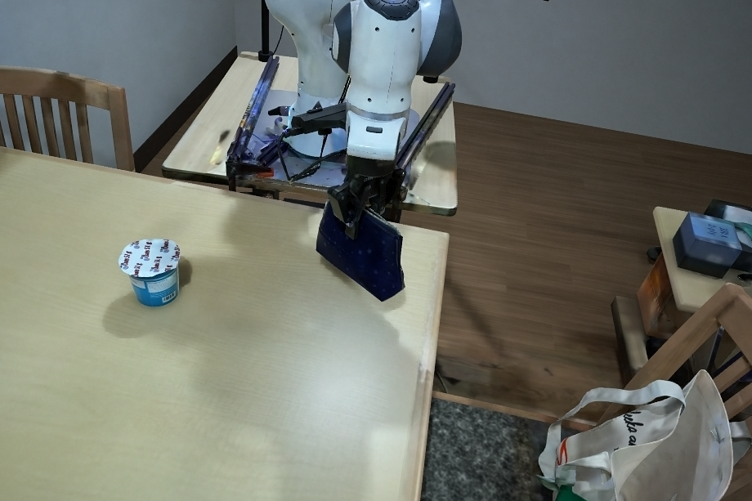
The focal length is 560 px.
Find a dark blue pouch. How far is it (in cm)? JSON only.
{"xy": [386, 278], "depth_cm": 87.3}
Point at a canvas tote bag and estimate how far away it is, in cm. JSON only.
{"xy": [633, 481], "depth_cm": 106.7}
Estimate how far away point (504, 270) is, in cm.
226.3
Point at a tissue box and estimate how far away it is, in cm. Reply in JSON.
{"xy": [715, 255], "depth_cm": 157.1}
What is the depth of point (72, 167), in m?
1.236
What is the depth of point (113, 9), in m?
2.158
